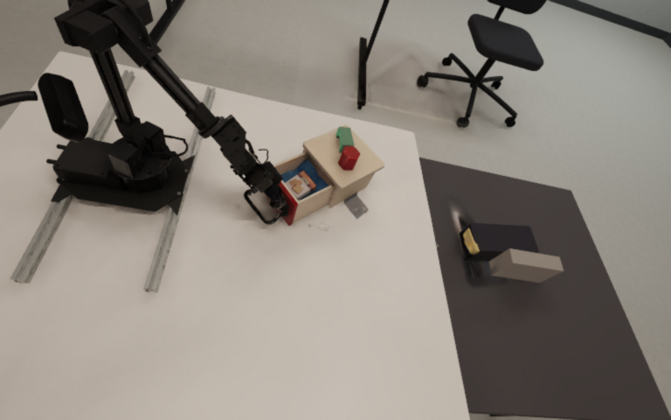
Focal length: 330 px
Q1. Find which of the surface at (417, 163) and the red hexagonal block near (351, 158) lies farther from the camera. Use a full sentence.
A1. Looking at the surface at (417, 163) and the red hexagonal block near (351, 158), the one further back is the surface at (417, 163).

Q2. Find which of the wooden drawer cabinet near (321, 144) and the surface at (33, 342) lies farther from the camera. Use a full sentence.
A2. Looking at the wooden drawer cabinet near (321, 144) and the surface at (33, 342), the one further back is the wooden drawer cabinet near (321, 144).

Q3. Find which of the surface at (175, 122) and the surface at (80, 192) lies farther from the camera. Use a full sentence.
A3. Looking at the surface at (175, 122) and the surface at (80, 192), the one further back is the surface at (175, 122).

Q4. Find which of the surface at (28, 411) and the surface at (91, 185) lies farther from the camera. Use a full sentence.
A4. Looking at the surface at (28, 411) and the surface at (91, 185), the one further back is the surface at (91, 185).

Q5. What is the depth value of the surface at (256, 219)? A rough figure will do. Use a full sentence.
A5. In camera coordinates, the surface at (256, 219) has a depth of 77 cm.

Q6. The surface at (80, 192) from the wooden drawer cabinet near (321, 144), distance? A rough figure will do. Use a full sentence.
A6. From the surface at (80, 192) to the wooden drawer cabinet near (321, 144) it is 51 cm.

